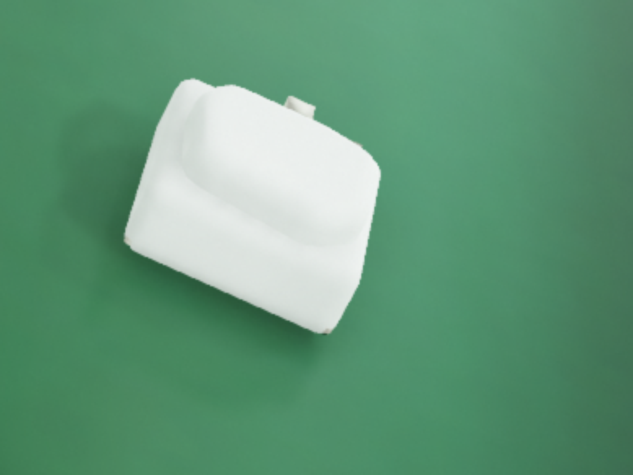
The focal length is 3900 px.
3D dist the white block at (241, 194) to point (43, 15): 3.1 inches
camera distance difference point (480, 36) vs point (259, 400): 5.5 inches
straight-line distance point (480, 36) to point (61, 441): 7.9 inches
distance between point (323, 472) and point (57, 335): 1.9 inches
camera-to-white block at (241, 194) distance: 25.4 inches
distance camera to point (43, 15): 27.8 inches
